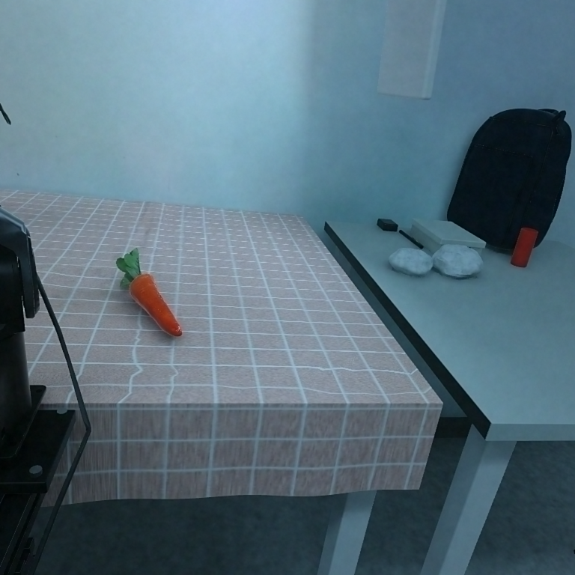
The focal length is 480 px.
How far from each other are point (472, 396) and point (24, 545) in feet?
1.55

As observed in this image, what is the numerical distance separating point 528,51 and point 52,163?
1195 millimetres

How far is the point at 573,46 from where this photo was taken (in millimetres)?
1223

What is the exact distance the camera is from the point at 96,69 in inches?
41.62

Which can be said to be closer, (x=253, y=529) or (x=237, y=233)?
(x=237, y=233)

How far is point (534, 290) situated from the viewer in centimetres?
96.3

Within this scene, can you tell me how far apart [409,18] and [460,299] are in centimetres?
48.7

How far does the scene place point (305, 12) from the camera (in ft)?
3.56

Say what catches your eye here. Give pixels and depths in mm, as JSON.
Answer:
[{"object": "red tin", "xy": [525, 239], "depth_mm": 1075}, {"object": "orange carrot", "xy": [150, 297], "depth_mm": 630}, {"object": "pale grey box", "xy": [454, 233], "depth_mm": 1116}]

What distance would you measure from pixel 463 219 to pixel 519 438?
0.81 meters

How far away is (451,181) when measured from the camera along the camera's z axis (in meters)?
1.31

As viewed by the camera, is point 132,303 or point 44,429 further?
point 132,303

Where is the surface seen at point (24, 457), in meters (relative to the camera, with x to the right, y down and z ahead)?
(-0.215, 0.139, 0.393)

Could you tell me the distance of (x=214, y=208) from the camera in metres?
1.21

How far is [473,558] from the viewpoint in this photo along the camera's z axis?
1.25 m

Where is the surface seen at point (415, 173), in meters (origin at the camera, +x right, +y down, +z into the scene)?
(0.343, -0.305, 1.285)

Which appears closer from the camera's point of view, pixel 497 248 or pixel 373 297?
pixel 497 248

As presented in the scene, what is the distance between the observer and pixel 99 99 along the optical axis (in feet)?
3.55
